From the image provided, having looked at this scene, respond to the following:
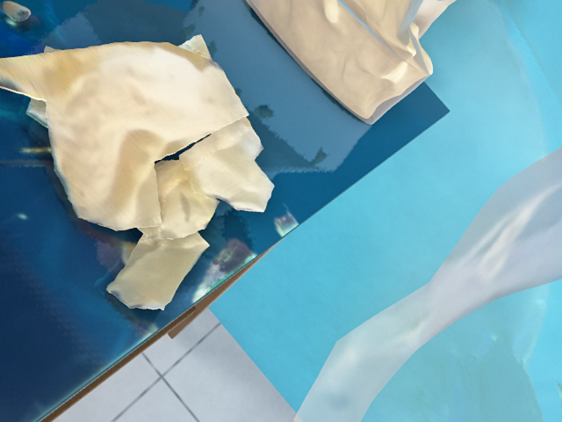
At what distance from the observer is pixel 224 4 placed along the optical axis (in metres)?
0.221

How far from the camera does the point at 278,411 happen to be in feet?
2.856

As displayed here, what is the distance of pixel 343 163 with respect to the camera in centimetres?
20.2

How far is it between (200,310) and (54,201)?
58.9cm

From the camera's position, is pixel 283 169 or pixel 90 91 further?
pixel 283 169

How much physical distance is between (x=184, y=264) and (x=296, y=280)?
1.766ft

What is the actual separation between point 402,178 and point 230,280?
29.2cm

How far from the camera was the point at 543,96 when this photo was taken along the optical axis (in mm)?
311

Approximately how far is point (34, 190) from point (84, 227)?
0.062 feet

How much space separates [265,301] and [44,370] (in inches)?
25.78

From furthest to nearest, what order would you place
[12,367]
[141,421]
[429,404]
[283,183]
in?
1. [141,421]
2. [429,404]
3. [283,183]
4. [12,367]

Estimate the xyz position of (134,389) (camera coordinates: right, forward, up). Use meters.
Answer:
(-0.293, 0.766, -0.358)

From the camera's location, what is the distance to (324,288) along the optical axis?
611mm

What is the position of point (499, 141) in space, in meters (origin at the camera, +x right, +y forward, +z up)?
(0.210, 0.349, 0.067)

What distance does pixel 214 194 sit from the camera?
13.1 centimetres

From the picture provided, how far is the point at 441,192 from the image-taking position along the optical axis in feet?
1.342

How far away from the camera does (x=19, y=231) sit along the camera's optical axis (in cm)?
11.4

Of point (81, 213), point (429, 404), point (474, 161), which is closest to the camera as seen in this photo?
point (81, 213)

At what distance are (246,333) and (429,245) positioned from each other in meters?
0.537

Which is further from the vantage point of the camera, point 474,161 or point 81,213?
point 474,161

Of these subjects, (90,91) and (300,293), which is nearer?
(90,91)

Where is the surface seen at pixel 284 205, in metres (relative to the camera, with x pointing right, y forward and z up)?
(0.002, 0.167, 0.003)

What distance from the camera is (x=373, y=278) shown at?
532mm
